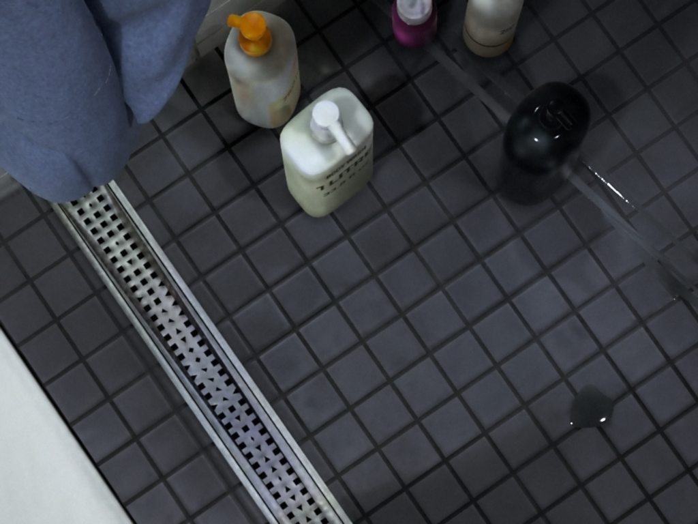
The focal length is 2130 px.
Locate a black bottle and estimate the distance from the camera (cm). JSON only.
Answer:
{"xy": [549, 134], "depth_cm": 207.3}

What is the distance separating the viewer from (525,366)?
224.3 centimetres

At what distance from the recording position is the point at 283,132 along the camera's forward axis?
2043 millimetres

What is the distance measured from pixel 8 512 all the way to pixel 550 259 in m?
0.629

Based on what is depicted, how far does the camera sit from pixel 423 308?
2.253 metres

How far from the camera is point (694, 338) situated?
2.245 meters

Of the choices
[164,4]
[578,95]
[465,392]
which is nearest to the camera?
[164,4]

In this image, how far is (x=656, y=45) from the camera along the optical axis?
229.4 centimetres

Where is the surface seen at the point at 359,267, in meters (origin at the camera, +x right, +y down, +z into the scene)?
(0.011, 0.006, 2.261)

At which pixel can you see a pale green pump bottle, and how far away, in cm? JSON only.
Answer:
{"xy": [317, 180], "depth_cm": 206.9}

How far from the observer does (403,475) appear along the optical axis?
2227 mm

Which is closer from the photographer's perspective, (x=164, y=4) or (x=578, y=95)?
(x=164, y=4)

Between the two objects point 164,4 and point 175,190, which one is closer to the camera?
point 164,4

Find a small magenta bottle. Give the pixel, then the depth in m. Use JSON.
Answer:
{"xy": [410, 17], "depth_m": 2.204}

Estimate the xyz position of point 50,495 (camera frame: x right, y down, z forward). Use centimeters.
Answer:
(-31.2, 24.4, 222.7)

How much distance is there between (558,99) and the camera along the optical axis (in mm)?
2015

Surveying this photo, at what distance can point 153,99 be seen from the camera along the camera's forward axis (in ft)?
5.226

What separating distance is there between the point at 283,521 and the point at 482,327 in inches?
11.49

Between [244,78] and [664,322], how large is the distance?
0.523 m

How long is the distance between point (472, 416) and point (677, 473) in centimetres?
22.3
